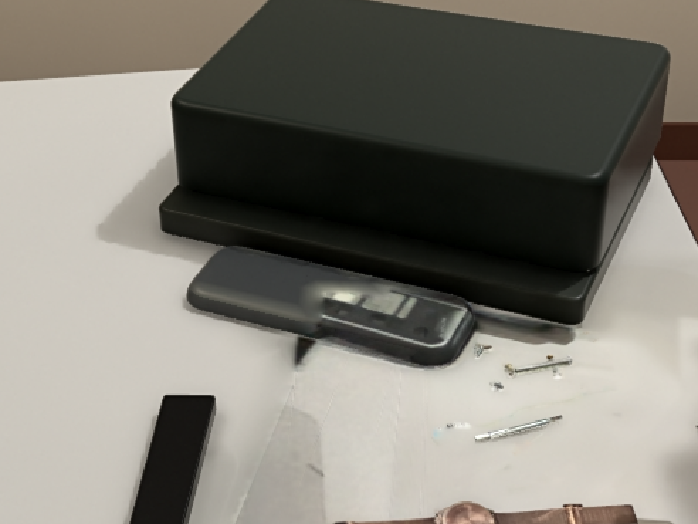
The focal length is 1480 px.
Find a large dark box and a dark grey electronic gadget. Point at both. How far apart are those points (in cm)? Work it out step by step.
Large dark box: pixel (353, 166), depth ≈ 134.9 cm
Dark grey electronic gadget: pixel (443, 315), depth ≈ 129.6 cm
Gap in the image plane ≈ 15.3 cm
Depth gap = 134.9 - 129.6 = 5.3 cm
Total distance = √(gap in the image plane² + depth gap²) = √(15.3² + 5.3²) = 16.2 cm
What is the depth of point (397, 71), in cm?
142.0
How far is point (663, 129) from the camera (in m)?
2.87
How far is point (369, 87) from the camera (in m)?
1.40
